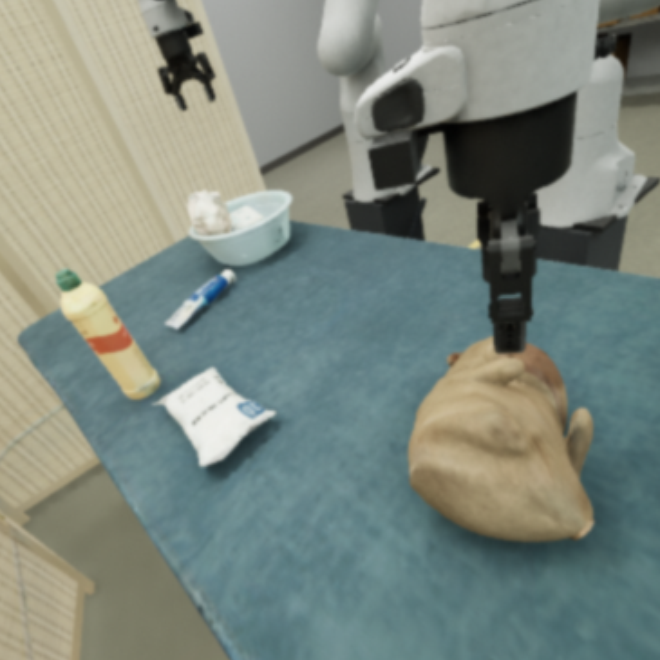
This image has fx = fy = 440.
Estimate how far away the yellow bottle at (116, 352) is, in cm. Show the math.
Actual size: about 20.2 cm
Opposite edges: (74, 289), (146, 397)
Size in pixels = sqrt((146 - 74)^2 + (397 - 289)^2) = 130 px
Depth = focal length * actual size / size in pixels = 440 * 20.2 / 130 = 68.4 cm
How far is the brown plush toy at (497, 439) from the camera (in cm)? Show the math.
Actual size: about 15.9 cm
Opposite edges: (410, 439), (591, 439)
Size in pixels = 591 - 410 = 181 px
Depth = focal length * actual size / size in pixels = 440 * 15.9 / 181 = 38.7 cm
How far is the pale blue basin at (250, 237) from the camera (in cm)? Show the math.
Actual size: about 23.2 cm
Opposite edges: (211, 254), (292, 198)
Size in pixels = sqrt((292 - 211)^2 + (254 - 198)^2) = 98 px
Depth = focal length * actual size / size in pixels = 440 * 23.2 / 98 = 104.2 cm
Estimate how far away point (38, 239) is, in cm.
137.5
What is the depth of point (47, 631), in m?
1.11
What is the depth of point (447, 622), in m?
0.36
